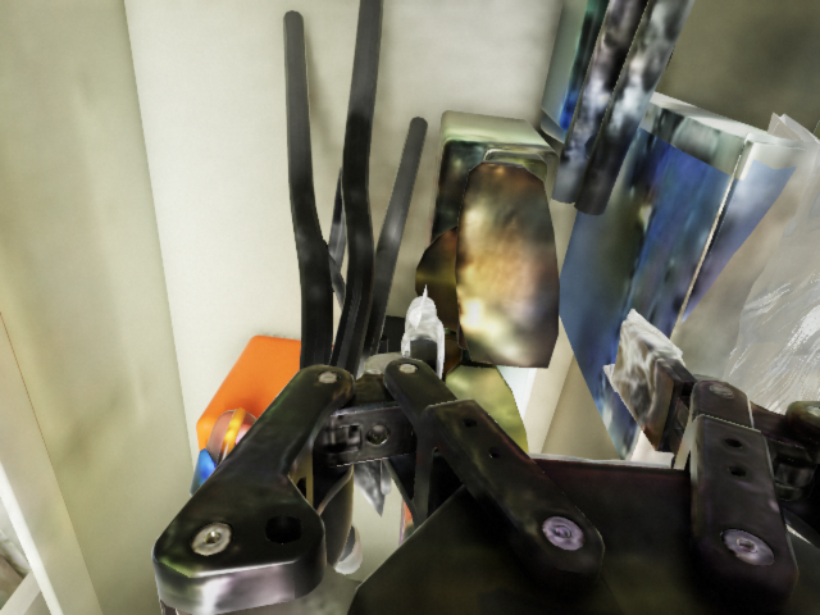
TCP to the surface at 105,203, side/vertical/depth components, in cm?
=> 22.5 to the left, 2.1 up, 13.7 forward
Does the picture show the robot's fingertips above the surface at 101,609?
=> Yes
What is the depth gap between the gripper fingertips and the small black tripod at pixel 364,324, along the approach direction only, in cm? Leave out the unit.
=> 1.6
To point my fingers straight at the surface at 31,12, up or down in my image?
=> up
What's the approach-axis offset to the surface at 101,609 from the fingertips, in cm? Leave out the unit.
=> 8.4
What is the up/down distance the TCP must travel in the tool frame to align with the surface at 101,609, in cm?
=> 25.0 down
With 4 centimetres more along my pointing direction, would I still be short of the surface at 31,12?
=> Yes
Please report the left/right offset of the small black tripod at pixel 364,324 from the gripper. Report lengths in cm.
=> 5.6 to the left
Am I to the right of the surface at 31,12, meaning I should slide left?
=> Yes
